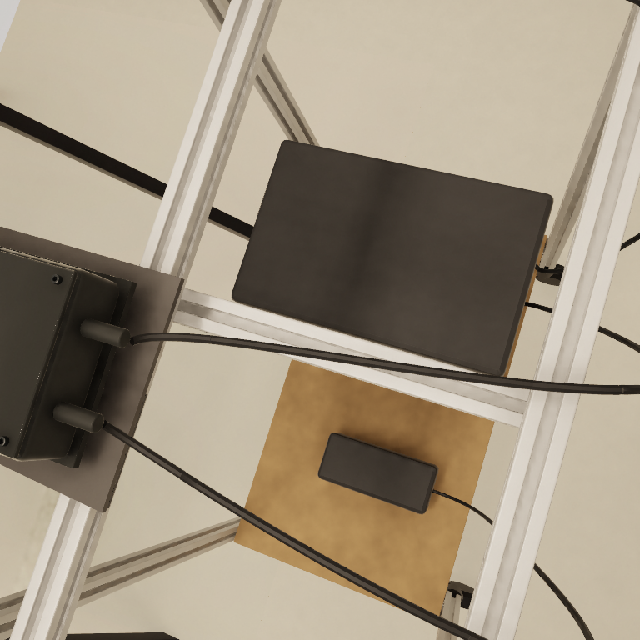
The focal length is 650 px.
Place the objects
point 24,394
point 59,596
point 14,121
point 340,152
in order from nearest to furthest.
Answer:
point 24,394 → point 59,596 → point 340,152 → point 14,121

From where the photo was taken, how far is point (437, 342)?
0.536 m

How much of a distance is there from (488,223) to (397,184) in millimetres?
87

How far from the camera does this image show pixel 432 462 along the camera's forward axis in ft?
2.661

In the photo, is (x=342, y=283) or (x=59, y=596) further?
(x=342, y=283)

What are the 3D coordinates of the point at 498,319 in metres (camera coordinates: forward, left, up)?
(0.527, -0.146, 0.000)

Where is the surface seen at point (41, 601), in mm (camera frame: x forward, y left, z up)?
(334, 144, -145)

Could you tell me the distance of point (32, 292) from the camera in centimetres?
29.1

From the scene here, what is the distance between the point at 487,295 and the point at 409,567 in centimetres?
41.9

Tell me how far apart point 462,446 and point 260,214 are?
404mm

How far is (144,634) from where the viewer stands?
0.999 meters

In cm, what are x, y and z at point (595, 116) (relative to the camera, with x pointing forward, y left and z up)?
(47.7, -20.3, 15.0)

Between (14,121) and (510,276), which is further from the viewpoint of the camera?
(14,121)

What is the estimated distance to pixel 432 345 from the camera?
0.536 m

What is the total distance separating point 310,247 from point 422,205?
0.104 meters

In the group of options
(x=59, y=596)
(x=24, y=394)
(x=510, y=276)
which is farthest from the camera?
(x=510, y=276)

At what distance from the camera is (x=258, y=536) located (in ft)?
2.777

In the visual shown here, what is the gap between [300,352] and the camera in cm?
28.8

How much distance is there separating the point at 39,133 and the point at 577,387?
750 mm

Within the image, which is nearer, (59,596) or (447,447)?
(59,596)

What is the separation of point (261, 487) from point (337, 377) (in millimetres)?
178

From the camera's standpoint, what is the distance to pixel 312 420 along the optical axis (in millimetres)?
856

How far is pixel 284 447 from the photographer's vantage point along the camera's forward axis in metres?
0.859
